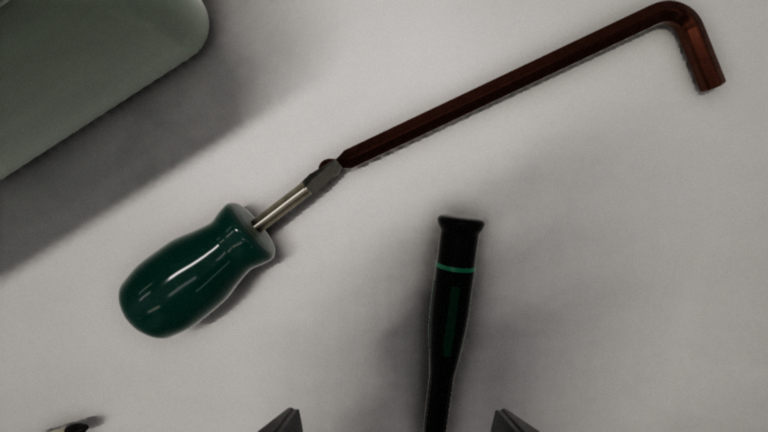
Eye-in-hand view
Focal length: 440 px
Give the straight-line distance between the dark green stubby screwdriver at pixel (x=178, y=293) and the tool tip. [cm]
9.1
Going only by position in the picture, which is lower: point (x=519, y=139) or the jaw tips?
The jaw tips
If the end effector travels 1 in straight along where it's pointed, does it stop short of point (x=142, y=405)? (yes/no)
Yes
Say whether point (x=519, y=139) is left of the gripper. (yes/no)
No
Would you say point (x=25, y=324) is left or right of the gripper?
left
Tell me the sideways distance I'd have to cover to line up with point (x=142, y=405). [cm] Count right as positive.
-11.1
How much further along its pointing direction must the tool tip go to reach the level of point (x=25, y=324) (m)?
0.066
